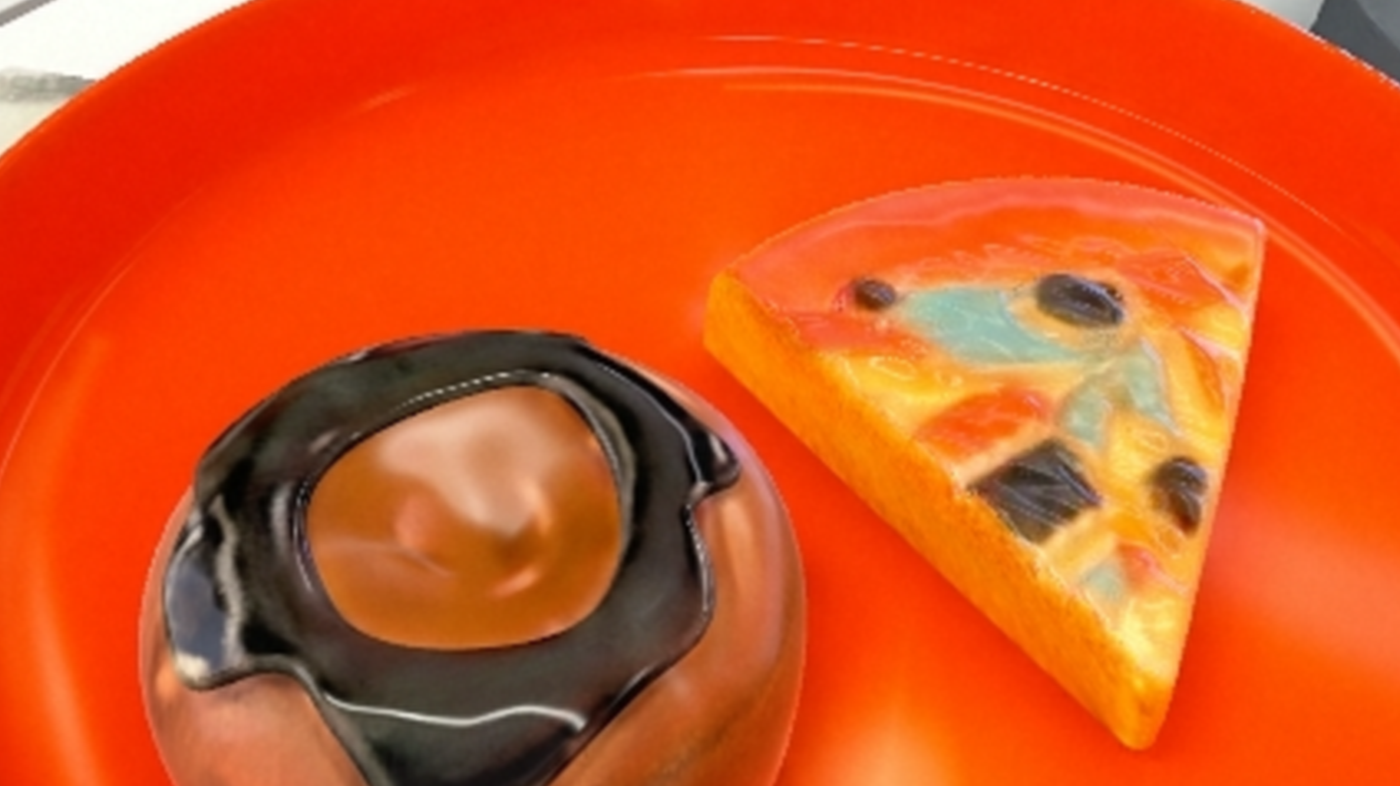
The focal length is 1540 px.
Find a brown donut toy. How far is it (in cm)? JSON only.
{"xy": [391, 615], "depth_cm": 12.6}
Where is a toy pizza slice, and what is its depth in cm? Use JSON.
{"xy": [922, 351], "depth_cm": 15.9}
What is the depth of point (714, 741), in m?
0.123
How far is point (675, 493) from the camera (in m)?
0.130
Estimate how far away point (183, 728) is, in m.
0.123
